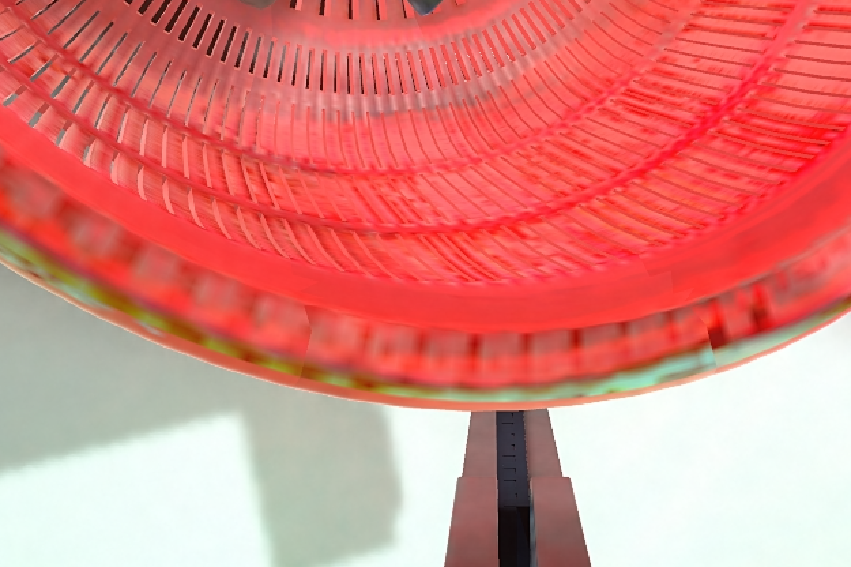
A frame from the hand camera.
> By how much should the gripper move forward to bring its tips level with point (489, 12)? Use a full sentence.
Measured along the approach axis, the fingertips are short of point (489, 12) by 0.05 meters.
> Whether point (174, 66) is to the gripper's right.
No.
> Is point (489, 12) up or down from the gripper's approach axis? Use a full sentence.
In the tool frame, pointing straight at point (489, 12) requires the gripper to move up.
